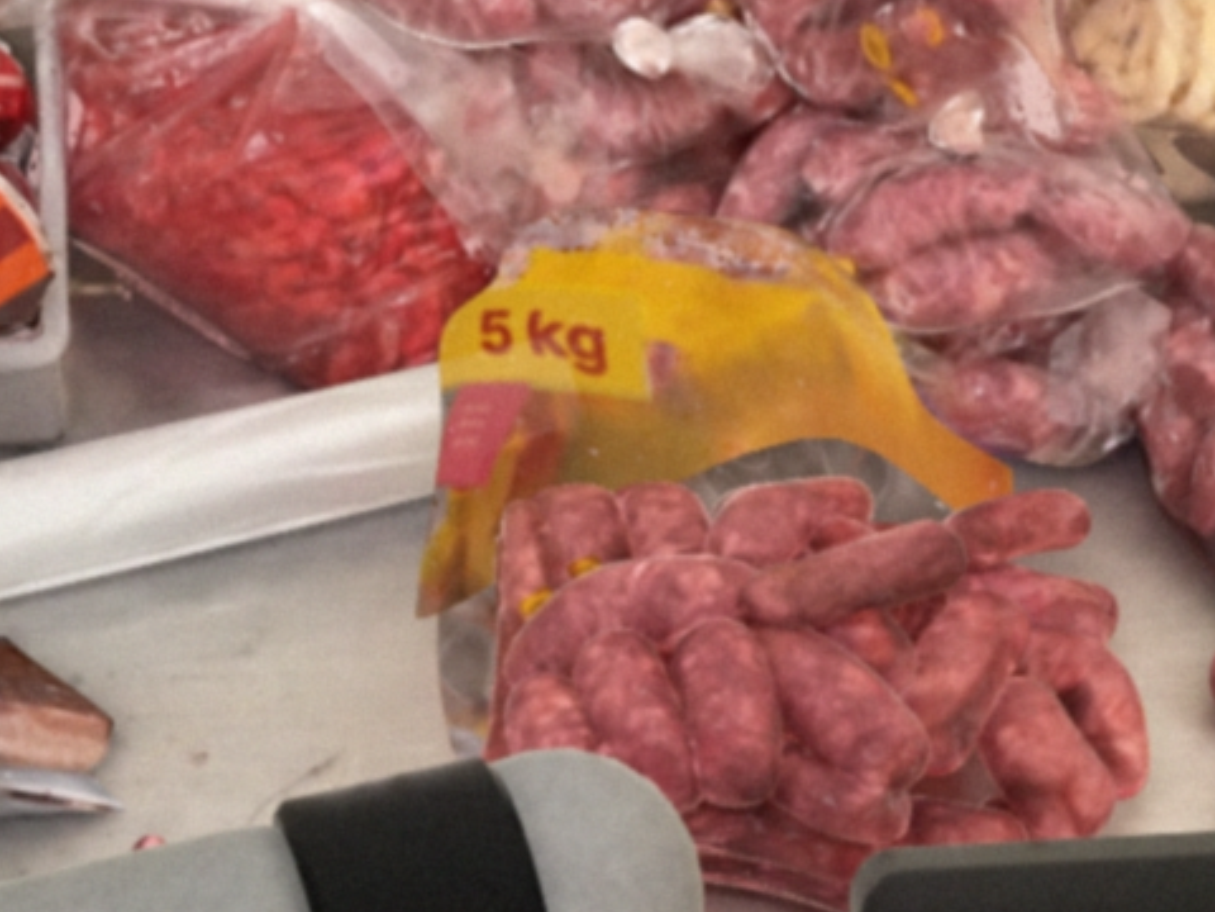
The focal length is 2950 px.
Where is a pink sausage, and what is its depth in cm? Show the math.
Position in the image: (894, 578)
Opposite edges: (749, 612), (964, 546)
Size in the image = sqrt((964 - 749)^2 + (612 - 546)^2) = 225 px
Real size: about 10.8 cm
Distance = focal length * real size / size in the image = 2950 * 10.8 / 225 = 141.6 cm
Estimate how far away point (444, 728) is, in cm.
147.2
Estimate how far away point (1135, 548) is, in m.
1.536
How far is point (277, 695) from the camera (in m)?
1.481
